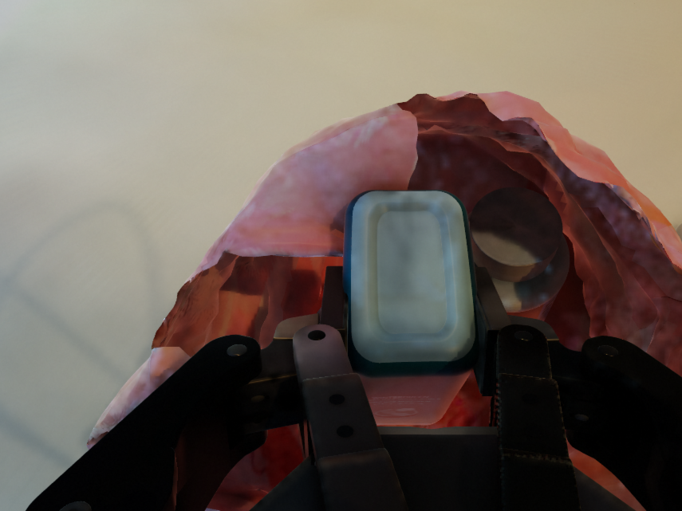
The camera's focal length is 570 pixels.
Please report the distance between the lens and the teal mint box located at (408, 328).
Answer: Approx. 156 millimeters.
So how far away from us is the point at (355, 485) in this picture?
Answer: Approx. 89 millimeters.
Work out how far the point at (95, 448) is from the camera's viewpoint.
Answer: Approx. 107 millimeters.
